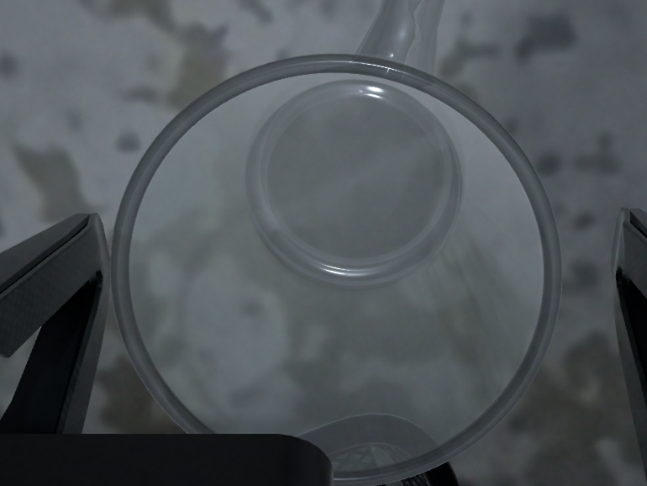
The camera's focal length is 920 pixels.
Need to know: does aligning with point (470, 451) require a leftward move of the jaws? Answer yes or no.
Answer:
No.
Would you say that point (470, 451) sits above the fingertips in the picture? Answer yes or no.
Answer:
No.
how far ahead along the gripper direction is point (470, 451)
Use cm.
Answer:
Roughly 3 cm.
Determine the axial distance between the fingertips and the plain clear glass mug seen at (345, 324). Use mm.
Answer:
Close to 15 mm.
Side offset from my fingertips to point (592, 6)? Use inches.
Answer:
2 in right or so.
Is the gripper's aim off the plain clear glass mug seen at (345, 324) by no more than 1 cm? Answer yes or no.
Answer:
No.
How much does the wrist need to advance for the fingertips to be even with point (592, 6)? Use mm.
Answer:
Close to 73 mm.
